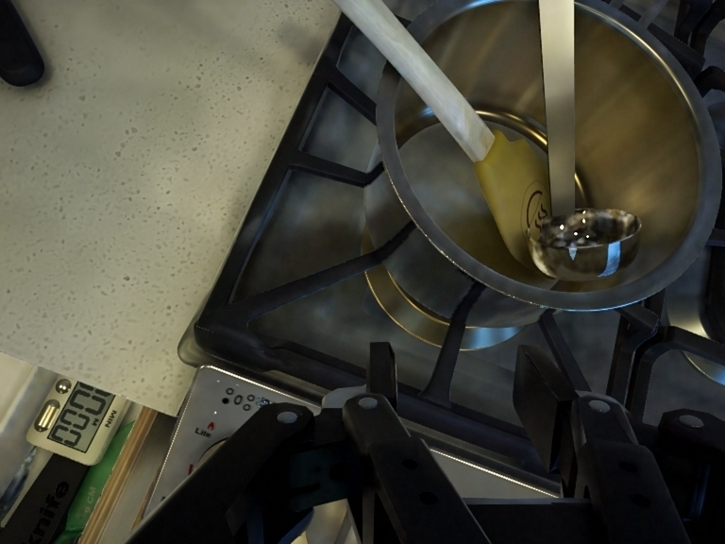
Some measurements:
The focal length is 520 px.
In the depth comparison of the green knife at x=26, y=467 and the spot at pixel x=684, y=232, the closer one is the spot at pixel x=684, y=232.
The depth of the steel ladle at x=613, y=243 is 10 inches.
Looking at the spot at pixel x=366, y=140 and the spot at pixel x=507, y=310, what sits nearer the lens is the spot at pixel x=507, y=310.
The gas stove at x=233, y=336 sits 12 inches from the camera.
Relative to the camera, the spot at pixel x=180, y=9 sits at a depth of 16 inches.
